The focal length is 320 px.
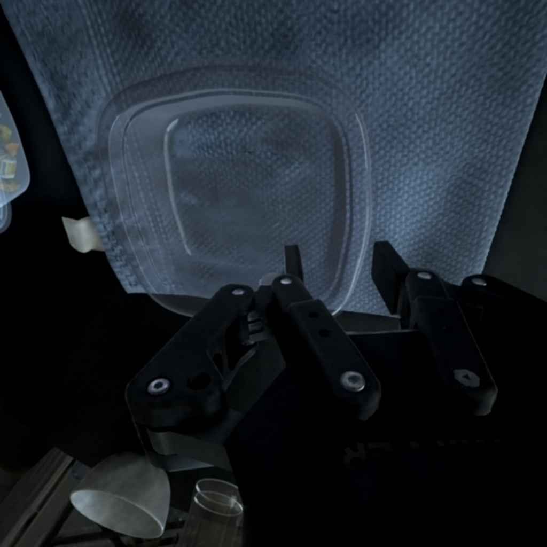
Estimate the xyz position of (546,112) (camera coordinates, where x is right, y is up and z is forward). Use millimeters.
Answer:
(168, 99, 198)

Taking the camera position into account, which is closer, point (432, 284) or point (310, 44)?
point (432, 284)

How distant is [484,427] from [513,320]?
0.202 ft

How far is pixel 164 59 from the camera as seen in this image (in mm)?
213

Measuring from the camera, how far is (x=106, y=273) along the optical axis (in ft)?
1.130

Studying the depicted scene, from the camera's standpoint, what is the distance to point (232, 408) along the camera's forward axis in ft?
1.427

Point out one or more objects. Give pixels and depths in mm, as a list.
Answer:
- clear plastic container [223, 223]: 272 mm
- white bowl [118, 489]: 475 mm

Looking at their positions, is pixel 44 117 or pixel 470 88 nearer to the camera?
pixel 470 88

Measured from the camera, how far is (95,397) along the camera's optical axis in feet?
1.608

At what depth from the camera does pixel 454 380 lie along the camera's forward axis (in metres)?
0.073

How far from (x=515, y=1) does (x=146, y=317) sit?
391 millimetres

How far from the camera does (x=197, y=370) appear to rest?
84 mm

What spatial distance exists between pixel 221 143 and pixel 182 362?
7.55 inches

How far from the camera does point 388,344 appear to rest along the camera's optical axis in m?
0.094

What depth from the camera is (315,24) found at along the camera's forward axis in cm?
18.9

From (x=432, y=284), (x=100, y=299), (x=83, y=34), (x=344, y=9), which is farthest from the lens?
(x=100, y=299)

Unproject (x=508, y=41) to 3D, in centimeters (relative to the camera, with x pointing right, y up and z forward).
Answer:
(13.0, 12.8, 17.8)

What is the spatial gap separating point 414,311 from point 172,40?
220mm
